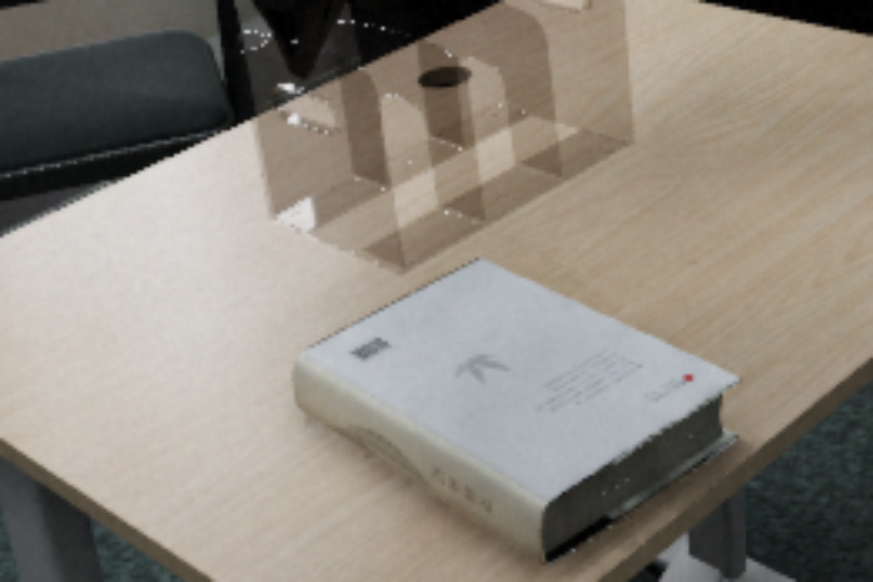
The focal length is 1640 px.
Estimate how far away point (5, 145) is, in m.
1.96
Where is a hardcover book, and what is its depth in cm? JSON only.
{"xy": [490, 352], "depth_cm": 93.6}
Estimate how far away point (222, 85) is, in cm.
210.4
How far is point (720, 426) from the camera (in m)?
0.89
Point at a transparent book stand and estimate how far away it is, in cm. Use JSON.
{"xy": [510, 71], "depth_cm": 115.5}
